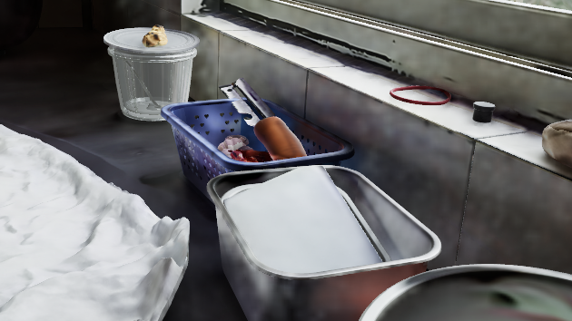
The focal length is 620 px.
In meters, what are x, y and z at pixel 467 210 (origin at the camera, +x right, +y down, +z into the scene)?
(0.106, 0.030, 0.358)

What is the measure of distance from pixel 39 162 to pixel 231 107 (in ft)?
0.549

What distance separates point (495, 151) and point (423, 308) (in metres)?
0.118

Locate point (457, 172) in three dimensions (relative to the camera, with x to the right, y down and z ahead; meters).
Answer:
(0.101, 0.007, 0.361)

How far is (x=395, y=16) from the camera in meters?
0.547

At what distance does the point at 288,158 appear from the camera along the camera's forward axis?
0.435 meters

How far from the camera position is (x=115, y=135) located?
61.6 centimetres

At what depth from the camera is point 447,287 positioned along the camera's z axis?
257 millimetres

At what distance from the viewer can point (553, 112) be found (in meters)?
0.355

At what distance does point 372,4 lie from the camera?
57.4cm

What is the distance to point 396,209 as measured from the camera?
0.345 metres

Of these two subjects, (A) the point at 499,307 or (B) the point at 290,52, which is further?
(B) the point at 290,52

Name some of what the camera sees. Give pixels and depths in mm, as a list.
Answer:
- vegetable peeler (271, 138): 472 mm
- red rubber band (393, 95): 419 mm
- container lid (122, 39): 657 mm

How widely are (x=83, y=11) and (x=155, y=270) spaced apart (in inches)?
37.71

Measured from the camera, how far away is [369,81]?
47.0 cm

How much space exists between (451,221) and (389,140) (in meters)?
0.074

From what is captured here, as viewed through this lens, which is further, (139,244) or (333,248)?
(139,244)

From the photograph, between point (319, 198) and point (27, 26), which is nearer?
point (319, 198)
